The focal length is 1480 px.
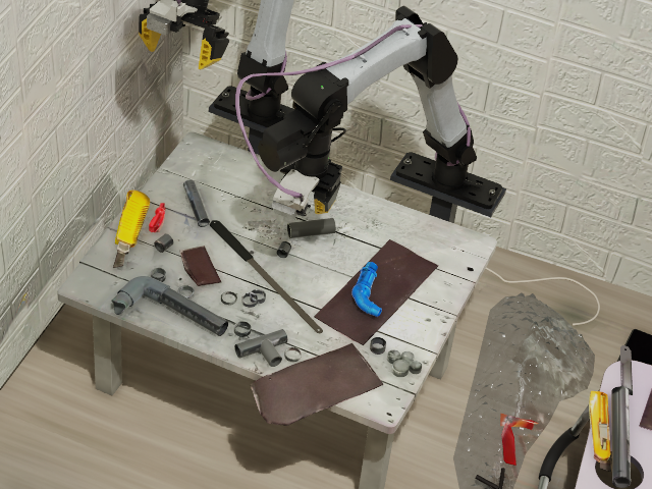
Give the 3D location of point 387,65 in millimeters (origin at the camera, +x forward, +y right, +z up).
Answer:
(2437, 102, 295)

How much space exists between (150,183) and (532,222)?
0.84m

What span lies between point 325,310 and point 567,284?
2.465ft

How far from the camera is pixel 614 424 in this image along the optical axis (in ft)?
8.14

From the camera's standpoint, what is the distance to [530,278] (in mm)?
3146

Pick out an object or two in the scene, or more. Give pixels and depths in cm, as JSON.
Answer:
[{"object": "brown sandpaper sheet", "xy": [318, 373], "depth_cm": 248.9}, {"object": "gray pipe", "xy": [165, 293], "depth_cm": 255.3}, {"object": "clear plastic bag", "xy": [527, 329], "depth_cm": 291.2}, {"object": "red wrapper", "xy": [508, 445], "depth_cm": 277.9}]

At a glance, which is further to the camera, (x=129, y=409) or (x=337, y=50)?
(x=337, y=50)

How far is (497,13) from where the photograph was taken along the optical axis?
111.52 inches

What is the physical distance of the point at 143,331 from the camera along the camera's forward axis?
8.327ft

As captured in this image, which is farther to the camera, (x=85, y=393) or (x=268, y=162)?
(x=85, y=393)

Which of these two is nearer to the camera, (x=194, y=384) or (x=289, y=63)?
(x=194, y=384)

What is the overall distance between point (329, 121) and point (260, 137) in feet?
2.01

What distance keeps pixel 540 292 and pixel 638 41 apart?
615mm

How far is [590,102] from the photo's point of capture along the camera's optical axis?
2.88m

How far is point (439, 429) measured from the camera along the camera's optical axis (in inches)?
111.28

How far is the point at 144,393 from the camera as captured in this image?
9.285ft

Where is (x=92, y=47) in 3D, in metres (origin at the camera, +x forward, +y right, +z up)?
(2.747, -0.434, 0.366)

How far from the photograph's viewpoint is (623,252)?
308.9cm
